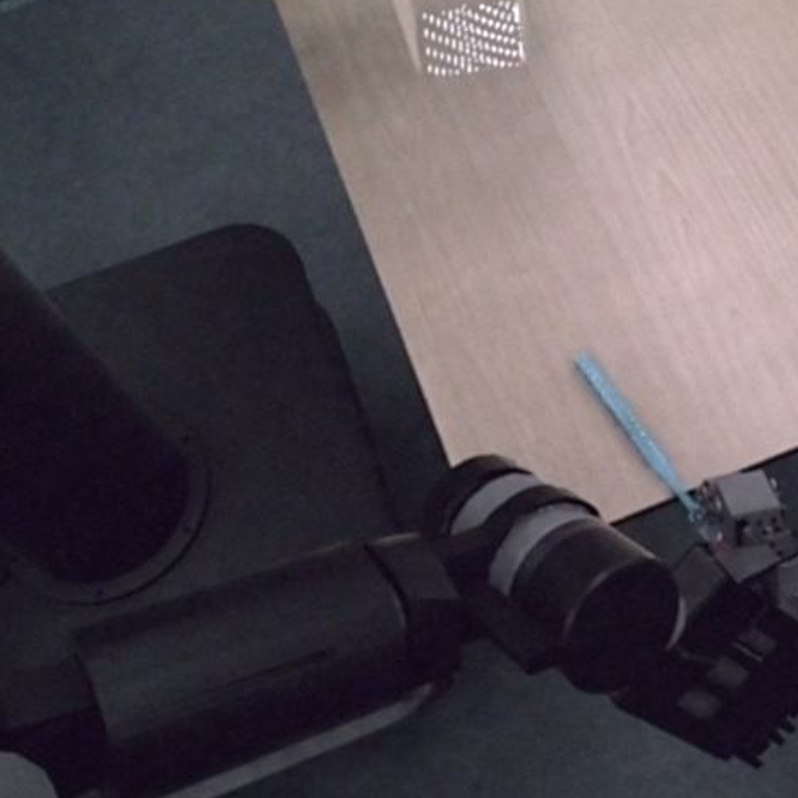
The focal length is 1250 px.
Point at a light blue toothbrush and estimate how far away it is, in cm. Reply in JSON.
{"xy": [642, 445], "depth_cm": 94.5}
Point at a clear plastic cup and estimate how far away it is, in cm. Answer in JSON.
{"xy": [465, 6], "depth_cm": 117.0}
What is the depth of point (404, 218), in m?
1.066
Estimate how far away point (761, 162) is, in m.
1.068
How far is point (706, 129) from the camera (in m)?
1.088
